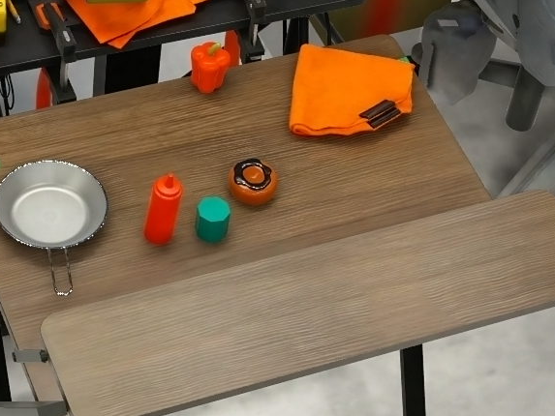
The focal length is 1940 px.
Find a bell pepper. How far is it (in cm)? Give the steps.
Pixel: (203, 76)
Edge pixels: (210, 41), (210, 91)
Span in pixels = 91 - 41 = 50 px
True span ≈ 6.4 cm
Distance from the camera = focal length · true span / span in pixels = 1940 · 6.4 / 50 = 248.3 cm
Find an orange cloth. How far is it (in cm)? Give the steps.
Pixel: (326, 78)
Edge pixels: (292, 89), (411, 103)
Span in pixels = √((411 - 292)² + (103 - 89)²) = 120 px
True span ≈ 15.3 cm
Distance from the camera = focal length · true span / span in pixels = 1940 · 15.3 / 120 = 247.3 cm
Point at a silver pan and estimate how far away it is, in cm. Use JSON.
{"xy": [40, 214], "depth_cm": 232.6}
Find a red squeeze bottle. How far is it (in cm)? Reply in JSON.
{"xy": [159, 220], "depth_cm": 227.6}
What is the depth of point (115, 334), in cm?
206.3
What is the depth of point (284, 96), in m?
2.491
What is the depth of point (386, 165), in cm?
242.8
